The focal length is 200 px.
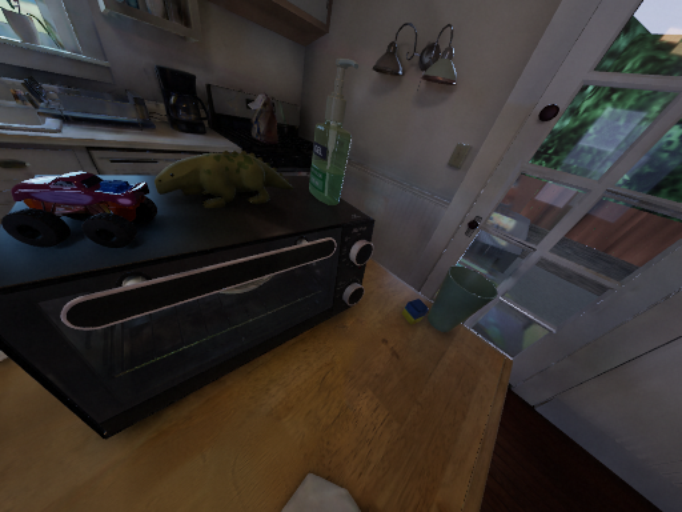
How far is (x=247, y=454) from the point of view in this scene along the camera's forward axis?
0.227m

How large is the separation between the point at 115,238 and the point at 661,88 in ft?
5.049

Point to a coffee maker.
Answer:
[169, 80]

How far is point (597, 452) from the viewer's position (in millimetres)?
1107

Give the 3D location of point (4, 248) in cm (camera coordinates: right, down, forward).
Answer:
(-23.8, -0.5, 14.1)

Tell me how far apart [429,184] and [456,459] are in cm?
140.3

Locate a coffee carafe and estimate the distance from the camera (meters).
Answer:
(189, 110), 1.262 meters

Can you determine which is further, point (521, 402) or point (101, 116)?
point (521, 402)

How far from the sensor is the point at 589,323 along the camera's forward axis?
99.5cm

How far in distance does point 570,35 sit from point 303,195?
1338 mm

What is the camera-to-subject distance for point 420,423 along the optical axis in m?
0.287

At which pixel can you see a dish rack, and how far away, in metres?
(68, 107), 0.934 metres

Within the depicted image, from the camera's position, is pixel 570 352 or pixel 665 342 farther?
pixel 570 352

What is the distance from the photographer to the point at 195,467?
0.695ft

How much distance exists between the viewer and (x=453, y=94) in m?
1.129

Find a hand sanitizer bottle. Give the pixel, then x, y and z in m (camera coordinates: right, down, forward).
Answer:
[329, 148], at (-0.016, -0.149, 0.277)

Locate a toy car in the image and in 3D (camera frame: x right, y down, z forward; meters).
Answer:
(104, 227), at (-0.178, -0.021, 0.150)

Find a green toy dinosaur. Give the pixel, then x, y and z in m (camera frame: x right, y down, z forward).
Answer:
(223, 183), at (-0.141, -0.087, 0.238)

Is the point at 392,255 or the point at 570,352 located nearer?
the point at 570,352

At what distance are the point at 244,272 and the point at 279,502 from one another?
0.791ft

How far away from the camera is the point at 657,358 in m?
0.884

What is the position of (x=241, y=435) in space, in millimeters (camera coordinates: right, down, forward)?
(-119, 214, 238)

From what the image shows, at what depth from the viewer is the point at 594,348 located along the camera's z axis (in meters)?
1.002
